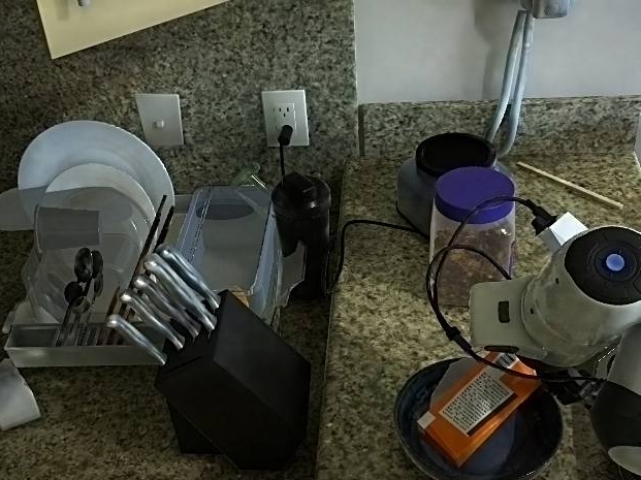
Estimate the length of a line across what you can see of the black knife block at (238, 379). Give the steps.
Actual span ≈ 20.5 cm
Opposite edges: (166, 361), (308, 398)
Apparent span = √((308 - 166)² + (398 - 361)²) = 147 px
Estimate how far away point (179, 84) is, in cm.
155.8
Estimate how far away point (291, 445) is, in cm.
117.2
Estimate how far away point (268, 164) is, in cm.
163.4
